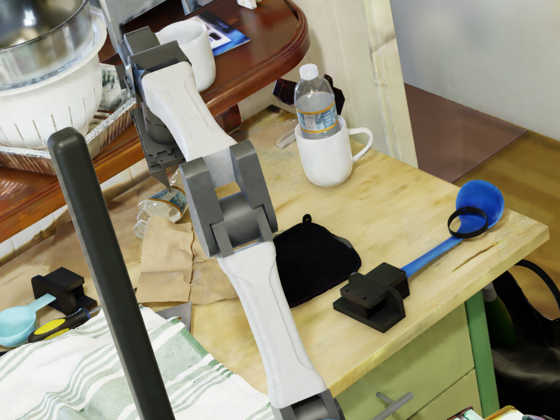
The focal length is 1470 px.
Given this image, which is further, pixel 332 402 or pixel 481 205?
pixel 481 205

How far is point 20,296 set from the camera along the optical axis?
2.288 meters

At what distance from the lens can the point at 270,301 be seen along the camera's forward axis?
1.753 metres

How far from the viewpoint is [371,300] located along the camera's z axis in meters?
2.032

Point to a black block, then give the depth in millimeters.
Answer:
[364, 302], 2035 millimeters

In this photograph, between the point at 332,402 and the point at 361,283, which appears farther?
the point at 361,283

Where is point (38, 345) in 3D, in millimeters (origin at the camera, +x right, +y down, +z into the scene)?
(-348, 195, 2116)

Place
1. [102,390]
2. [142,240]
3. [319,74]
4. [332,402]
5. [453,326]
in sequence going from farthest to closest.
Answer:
[319,74], [142,240], [453,326], [102,390], [332,402]

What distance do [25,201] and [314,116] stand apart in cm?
46.4

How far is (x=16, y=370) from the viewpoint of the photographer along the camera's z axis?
211.0cm

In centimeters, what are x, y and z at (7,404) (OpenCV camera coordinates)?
(-38.3, 27.5, 206.7)

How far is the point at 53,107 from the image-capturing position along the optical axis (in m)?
2.216

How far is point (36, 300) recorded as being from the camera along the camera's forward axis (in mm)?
2212

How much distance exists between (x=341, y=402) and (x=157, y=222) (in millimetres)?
425

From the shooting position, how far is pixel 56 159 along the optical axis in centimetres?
112.4

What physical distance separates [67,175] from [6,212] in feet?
3.604

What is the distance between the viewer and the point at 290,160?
2.459 metres

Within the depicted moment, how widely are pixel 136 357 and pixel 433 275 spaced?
95.5cm
